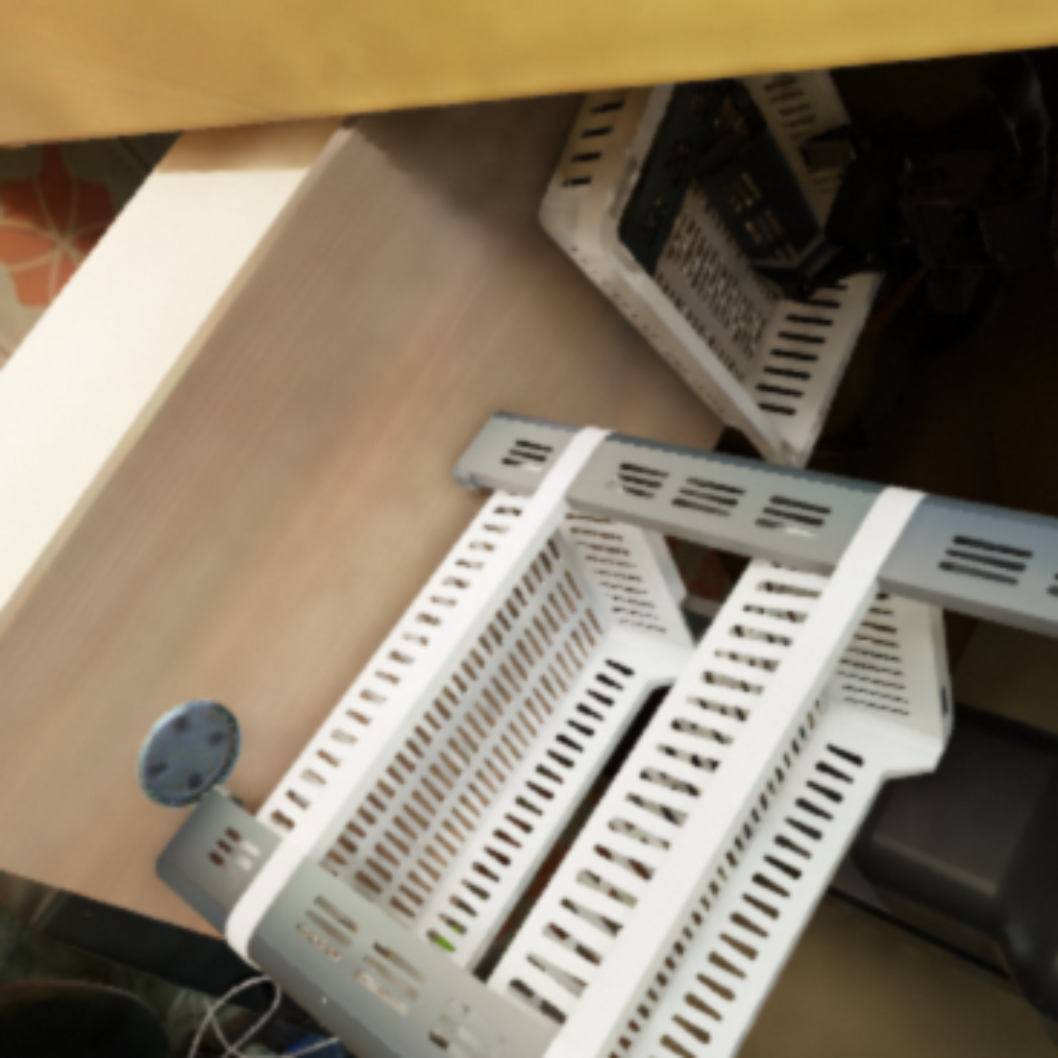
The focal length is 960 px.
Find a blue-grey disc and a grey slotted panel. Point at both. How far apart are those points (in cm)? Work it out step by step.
Blue-grey disc: at (197, 765), depth ≈ 61.3 cm
Grey slotted panel: at (364, 1030), depth ≈ 48.2 cm
Offset across the image ≈ 16.2 cm
Depth offset = 61.3 - 48.2 = 13.1 cm
Distance = sqrt(offset across the image^2 + depth offset^2) = sqrt(16.2^2 + 13.1^2) = 20.8 cm
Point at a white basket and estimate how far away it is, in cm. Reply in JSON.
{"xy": [586, 234], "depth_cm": 62.3}
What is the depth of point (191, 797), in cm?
61.7
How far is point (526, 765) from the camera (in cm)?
83.5
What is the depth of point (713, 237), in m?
0.842
